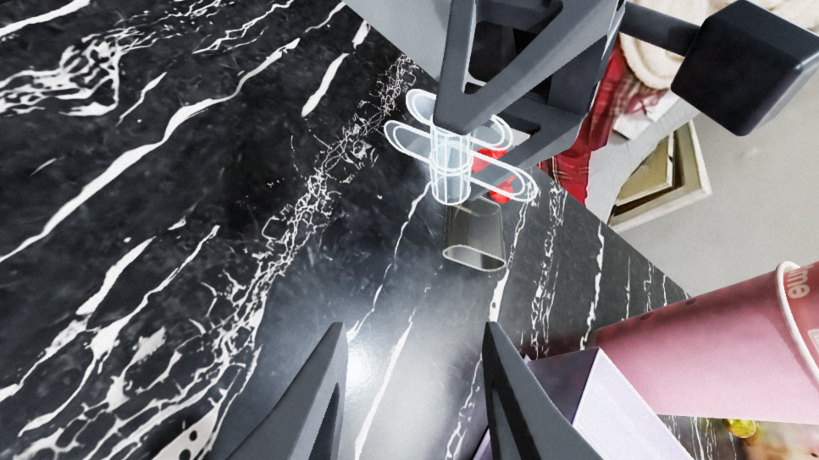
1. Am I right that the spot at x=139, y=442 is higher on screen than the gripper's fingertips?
no
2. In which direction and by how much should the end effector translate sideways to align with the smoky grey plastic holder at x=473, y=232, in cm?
right: 3.8
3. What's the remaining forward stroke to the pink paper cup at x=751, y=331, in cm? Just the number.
6.5
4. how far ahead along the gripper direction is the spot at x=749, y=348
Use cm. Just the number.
5.9
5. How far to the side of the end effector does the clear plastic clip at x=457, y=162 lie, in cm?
right: 1.7
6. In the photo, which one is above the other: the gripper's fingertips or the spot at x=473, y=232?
the spot at x=473, y=232
